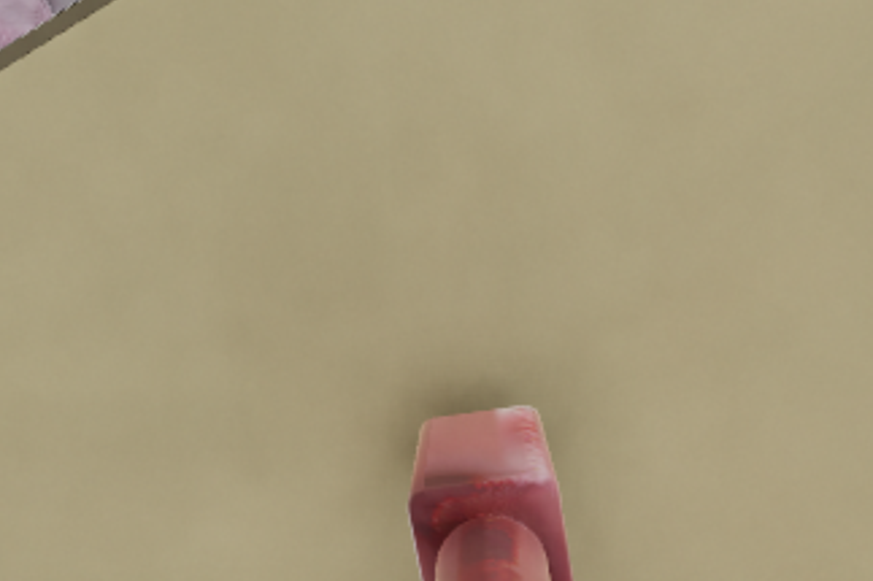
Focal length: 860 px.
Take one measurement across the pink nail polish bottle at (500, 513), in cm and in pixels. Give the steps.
Actual span ≈ 2.0 cm
Endpoints: (411, 528), (561, 504)
Apparent span = sqrt((561 - 411)^2 + (528 - 504)^2) = 152 px
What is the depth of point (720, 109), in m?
0.157
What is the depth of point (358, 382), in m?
0.164
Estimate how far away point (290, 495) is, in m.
0.168
